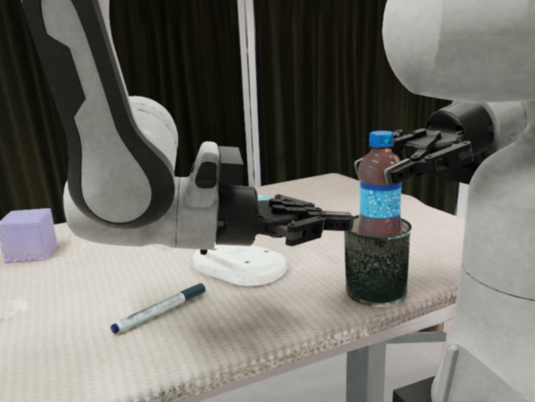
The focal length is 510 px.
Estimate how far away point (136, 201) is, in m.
0.475
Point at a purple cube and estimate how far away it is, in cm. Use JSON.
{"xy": [28, 232], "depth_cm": 84.1}
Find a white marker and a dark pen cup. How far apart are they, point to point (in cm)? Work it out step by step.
White marker: pixel (131, 320), depth ~ 64.0 cm
Dark pen cup: pixel (359, 290), depth ~ 67.2 cm
Offset in the image plane ~ 29.4 cm
Depth offset = 67.2 - 64.0 = 3.2 cm
Total distance = sqrt(offset in the image plane**2 + depth offset**2) = sqrt(29.4**2 + 3.2**2) = 29.6 cm
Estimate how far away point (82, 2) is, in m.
0.419
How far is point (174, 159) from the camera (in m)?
0.544
